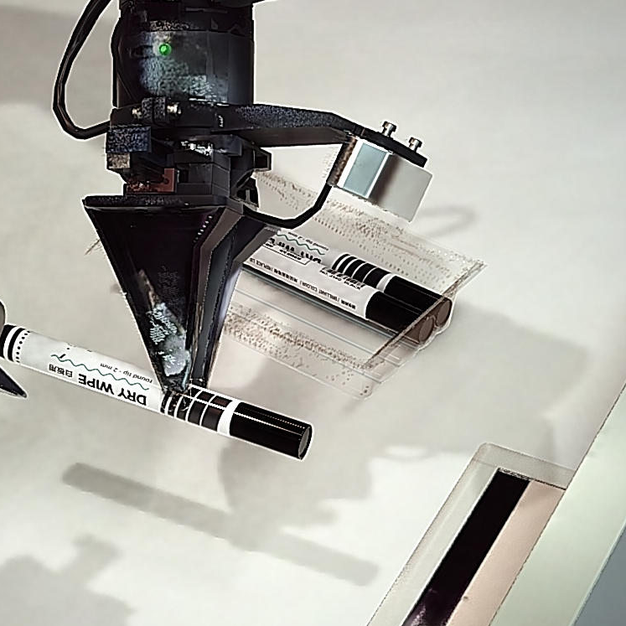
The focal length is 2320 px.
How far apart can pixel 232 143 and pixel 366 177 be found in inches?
2.42

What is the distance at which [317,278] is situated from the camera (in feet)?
3.734

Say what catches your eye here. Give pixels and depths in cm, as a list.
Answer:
- whiteboard marker (46, 353): 97.5 cm

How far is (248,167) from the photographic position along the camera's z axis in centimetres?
96.1

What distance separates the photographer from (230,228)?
3.106ft

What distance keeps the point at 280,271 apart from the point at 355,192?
9.36 inches

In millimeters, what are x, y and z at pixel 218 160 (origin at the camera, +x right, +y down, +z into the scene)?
(-38, -61, 934)

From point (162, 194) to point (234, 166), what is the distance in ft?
0.143

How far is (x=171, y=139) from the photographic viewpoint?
94.4cm

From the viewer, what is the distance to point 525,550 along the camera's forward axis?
1.012 m

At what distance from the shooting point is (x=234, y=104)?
3.134 feet

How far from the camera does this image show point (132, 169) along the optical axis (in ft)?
2.927

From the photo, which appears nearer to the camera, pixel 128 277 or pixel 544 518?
pixel 128 277

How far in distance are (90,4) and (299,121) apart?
12.6 centimetres

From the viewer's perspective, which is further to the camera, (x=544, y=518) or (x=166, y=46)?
(x=544, y=518)

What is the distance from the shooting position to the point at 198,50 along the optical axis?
3.113ft

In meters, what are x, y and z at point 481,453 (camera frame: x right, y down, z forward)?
(0.077, 0.065, 1.062)

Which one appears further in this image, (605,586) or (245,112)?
(245,112)
